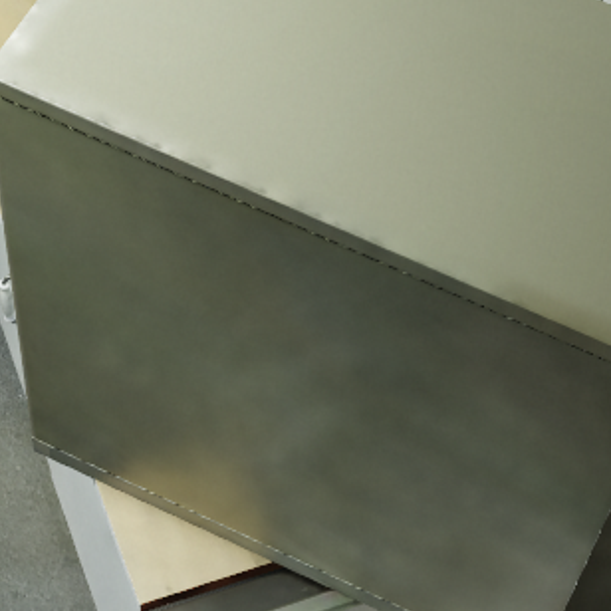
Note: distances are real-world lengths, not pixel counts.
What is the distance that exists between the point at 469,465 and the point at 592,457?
0.17 m

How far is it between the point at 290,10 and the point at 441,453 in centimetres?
48.8

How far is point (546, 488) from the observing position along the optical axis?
1924 millimetres

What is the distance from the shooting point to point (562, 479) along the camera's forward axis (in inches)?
74.57

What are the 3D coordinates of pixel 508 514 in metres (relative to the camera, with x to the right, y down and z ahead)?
(0.220, 0.227, 2.004)

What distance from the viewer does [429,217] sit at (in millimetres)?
1736

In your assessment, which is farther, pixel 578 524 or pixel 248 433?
pixel 248 433

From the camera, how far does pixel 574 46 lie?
1858mm

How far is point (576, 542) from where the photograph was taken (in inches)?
78.12

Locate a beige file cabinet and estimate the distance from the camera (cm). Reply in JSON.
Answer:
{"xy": [399, 403], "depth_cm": 192.4}

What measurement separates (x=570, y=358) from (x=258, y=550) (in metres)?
0.77

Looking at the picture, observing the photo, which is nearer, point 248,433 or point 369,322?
point 369,322

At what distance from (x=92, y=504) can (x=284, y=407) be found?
809mm

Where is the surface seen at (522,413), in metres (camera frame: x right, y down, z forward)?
(0.215, 0.107, 1.831)

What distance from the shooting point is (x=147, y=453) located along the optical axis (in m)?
2.29

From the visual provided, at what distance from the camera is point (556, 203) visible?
69.05 inches

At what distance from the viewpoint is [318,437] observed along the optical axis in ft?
6.76

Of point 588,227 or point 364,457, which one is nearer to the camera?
point 588,227
